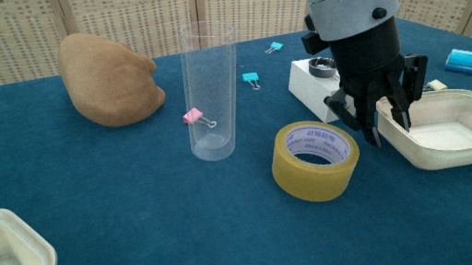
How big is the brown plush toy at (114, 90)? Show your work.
True size ~ 14.9 cm
Edges: (97, 35), (125, 124)
Apparent size = sqrt((125 - 97)**2 + (124 - 35)**2) = 93 px
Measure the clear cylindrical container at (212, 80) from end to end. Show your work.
True size ~ 18.0 cm
Edges: (207, 21), (207, 161)
Apparent size = 161 - 21 = 140 px
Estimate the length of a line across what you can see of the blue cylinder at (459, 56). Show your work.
True size ~ 4.2 cm
Edges: (458, 69), (461, 49)
Apparent size = sqrt((461 - 458)**2 + (69 - 49)**2) = 20 px
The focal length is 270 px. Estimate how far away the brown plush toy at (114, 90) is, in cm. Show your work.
Distance = focal length * true size / apparent size = 270 * 14.9 / 93 = 43.3 cm
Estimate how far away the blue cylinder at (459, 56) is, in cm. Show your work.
Distance = focal length * true size / apparent size = 270 * 4.2 / 20 = 56.7 cm
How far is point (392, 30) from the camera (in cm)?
30.2
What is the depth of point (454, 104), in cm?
44.0
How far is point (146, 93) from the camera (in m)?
0.444
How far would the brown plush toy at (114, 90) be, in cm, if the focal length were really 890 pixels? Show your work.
Distance = focal length * true size / apparent size = 890 * 14.9 / 93 = 142.6 cm
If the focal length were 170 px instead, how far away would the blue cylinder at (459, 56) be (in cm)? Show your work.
Distance = focal length * true size / apparent size = 170 * 4.2 / 20 = 35.7 cm
